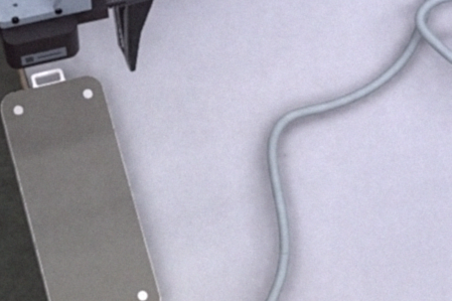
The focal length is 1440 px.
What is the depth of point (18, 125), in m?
0.943
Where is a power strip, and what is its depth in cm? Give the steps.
Location: (116, 282)
Edge pixels: (29, 225), (134, 198)
Span in pixels = sqrt((134 - 29)^2 + (225 - 198)^2) = 108 px
Real span ≈ 7.0 cm
Depth = focal length * real span / span in pixels = 1440 * 7.0 / 108 = 93.3 cm
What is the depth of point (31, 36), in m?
0.781
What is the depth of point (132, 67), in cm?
90.6
